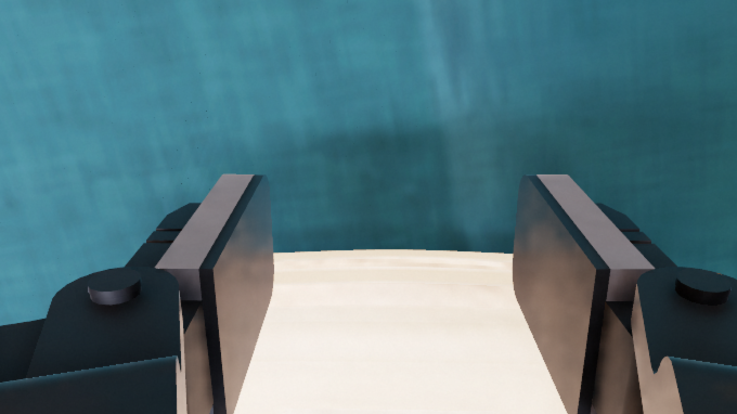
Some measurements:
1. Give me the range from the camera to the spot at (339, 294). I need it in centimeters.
13.8
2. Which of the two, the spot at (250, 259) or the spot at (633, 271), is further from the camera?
spot at (250, 259)
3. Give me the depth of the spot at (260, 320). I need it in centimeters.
10.2
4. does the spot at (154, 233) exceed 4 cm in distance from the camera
Yes
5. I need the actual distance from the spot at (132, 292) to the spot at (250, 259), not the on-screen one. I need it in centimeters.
3.0
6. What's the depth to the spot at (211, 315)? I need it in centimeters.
7.5
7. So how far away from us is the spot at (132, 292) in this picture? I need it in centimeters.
6.5
